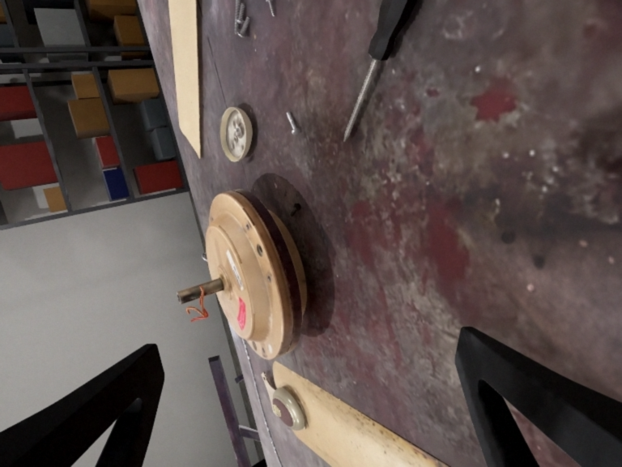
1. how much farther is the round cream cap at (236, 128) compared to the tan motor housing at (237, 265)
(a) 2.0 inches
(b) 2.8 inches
b
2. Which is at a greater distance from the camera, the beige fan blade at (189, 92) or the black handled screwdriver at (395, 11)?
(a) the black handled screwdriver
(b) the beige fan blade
b
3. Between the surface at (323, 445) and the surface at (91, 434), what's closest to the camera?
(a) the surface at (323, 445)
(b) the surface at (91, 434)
b
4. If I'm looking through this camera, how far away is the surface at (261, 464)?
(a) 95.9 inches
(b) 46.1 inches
b
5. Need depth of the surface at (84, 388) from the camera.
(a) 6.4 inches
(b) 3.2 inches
b
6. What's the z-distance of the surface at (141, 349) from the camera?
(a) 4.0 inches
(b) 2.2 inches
a
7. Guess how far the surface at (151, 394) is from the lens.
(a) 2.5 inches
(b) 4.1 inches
b
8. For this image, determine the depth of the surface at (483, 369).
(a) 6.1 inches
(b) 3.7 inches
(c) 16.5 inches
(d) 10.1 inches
b
